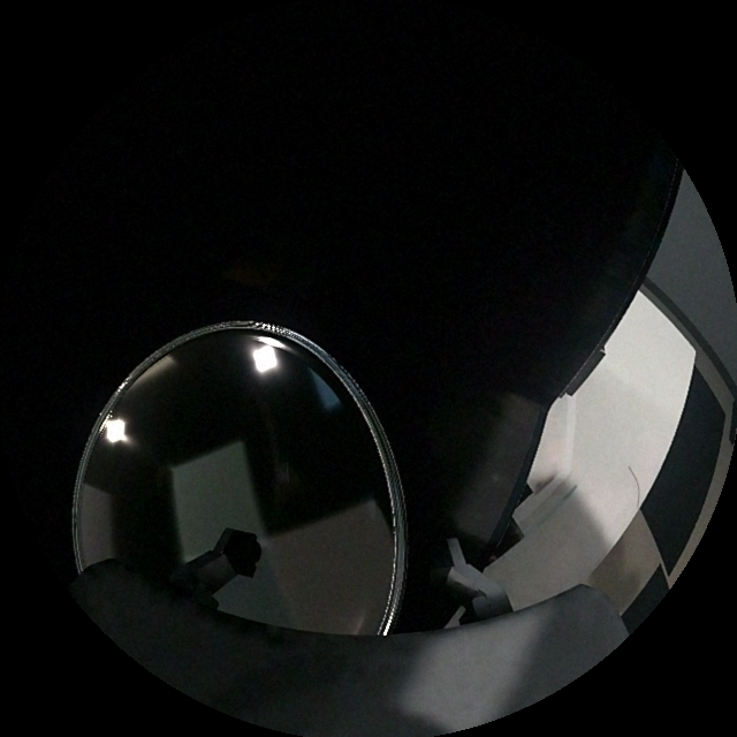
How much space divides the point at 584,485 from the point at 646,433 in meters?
0.122

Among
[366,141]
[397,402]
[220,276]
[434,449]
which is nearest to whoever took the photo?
[366,141]

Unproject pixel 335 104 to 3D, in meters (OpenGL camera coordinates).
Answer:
(-0.015, 0.124, -0.074)

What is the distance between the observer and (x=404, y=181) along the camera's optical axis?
0.095 m

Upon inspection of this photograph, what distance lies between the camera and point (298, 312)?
23.0 cm

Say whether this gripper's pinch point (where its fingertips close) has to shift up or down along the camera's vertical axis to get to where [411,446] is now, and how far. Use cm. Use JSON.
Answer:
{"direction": "up", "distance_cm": 3.7}

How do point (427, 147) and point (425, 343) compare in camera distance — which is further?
point (425, 343)

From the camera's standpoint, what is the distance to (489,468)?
0.128 m

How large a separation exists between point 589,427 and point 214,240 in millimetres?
454

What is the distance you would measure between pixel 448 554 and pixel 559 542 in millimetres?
143

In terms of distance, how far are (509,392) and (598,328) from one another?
0.255ft

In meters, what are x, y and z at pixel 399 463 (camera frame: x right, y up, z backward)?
(0.018, -0.055, -0.141)

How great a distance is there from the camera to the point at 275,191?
14.0 cm

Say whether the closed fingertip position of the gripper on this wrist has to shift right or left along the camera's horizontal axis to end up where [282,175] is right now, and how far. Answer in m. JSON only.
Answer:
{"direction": "left", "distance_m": 0.041}

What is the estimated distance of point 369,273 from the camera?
156 millimetres

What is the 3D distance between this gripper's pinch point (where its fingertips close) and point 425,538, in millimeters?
46

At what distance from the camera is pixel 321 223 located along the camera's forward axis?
144mm

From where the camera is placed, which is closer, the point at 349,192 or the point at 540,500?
the point at 349,192

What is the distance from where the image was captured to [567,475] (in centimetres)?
16.3

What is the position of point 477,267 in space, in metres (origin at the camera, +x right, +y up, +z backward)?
(0.052, 0.048, -0.109)

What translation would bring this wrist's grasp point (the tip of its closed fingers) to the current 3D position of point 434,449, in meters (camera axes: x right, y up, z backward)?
(0.052, 0.035, -0.043)

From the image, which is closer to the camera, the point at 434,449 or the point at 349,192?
the point at 349,192

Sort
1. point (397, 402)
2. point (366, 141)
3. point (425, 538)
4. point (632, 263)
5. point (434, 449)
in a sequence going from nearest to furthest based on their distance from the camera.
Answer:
point (632, 263) → point (366, 141) → point (425, 538) → point (434, 449) → point (397, 402)

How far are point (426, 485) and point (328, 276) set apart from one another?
0.508 ft

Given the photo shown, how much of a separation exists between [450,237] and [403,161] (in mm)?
42

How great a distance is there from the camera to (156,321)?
0.266m

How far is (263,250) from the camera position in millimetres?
204
